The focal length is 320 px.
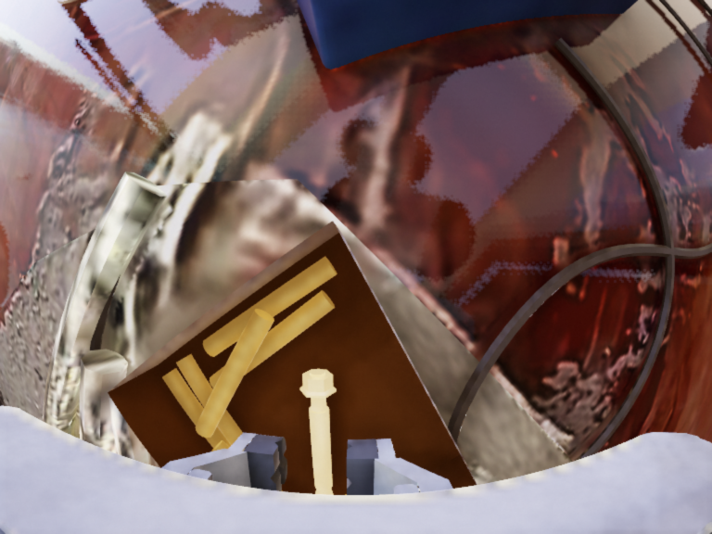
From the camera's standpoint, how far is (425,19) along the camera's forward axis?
10.9 centimetres

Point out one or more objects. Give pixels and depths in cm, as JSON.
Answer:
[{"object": "yellow cylindrical rod", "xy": [183, 397], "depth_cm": 11.2}, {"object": "dark cable", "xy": [472, 386], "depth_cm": 12.1}, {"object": "cream hexagonal fastener", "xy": [311, 388], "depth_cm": 10.8}, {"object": "beige bolt", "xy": [321, 419], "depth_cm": 11.0}]

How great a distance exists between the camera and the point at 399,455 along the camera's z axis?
120 millimetres

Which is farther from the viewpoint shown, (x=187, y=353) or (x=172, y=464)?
(x=187, y=353)

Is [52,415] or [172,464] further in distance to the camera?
[52,415]

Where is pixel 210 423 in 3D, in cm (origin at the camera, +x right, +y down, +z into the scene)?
(-5.7, 6.1, 10.5)

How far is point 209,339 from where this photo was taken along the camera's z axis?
0.112 m

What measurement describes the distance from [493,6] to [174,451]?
247mm

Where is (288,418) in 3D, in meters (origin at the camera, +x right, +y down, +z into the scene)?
(-0.028, 0.063, 0.120)

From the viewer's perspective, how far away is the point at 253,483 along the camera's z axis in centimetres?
7.8

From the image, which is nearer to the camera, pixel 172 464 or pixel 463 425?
pixel 172 464

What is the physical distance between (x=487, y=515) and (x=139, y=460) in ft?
0.564

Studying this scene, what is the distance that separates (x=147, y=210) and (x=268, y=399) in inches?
3.78

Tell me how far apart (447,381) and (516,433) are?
0.053 metres

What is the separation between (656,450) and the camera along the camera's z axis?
3.9 cm

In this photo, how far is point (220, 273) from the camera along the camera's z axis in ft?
0.419

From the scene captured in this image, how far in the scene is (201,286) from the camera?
0.128 m

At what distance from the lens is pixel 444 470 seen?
11.5cm
